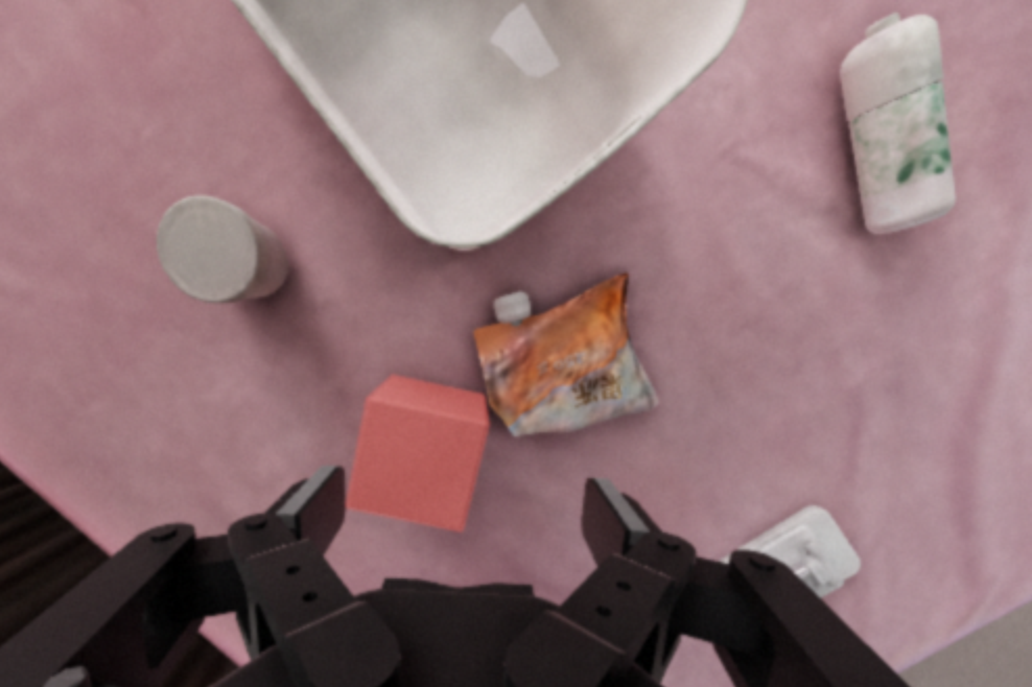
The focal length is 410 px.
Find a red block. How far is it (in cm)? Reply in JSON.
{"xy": [416, 458], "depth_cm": 22.9}
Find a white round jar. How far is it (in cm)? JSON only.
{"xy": [276, 280], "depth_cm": 26.2}
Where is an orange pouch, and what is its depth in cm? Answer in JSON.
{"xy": [546, 353], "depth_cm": 25.6}
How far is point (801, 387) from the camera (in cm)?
29.1
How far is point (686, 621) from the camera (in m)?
0.095
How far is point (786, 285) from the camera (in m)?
0.275
